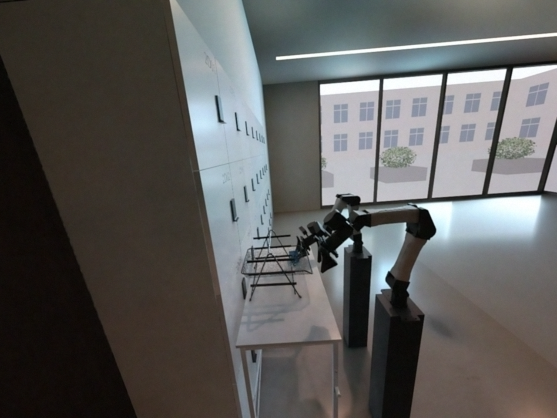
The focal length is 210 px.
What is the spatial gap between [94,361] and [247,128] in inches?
59.05

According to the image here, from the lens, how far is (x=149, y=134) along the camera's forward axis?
0.589m

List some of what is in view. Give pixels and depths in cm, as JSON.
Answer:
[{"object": "white locker door", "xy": [225, 244], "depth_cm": 83.2}, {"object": "black mesh rack", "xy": [278, 273], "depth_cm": 96.7}]

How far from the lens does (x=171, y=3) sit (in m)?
0.511

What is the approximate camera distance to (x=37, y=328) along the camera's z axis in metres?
0.575

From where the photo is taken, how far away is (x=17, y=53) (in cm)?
53.6

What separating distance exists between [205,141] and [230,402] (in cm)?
106.8

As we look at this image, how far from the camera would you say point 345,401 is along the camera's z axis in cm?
122.2

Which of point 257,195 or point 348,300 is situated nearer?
point 348,300

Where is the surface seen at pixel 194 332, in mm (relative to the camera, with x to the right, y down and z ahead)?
(-317, 465, 781)

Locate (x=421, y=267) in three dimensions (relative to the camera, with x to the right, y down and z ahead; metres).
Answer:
(1.691, 0.692, 2.444)

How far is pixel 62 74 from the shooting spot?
549 mm

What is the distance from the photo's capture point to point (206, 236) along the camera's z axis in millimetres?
674

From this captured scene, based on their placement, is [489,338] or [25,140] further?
[489,338]

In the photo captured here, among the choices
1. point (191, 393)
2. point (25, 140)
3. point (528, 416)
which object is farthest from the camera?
point (528, 416)

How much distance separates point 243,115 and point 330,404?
1950 millimetres

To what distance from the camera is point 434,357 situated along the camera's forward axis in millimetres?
1430

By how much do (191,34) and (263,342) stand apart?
106.6cm
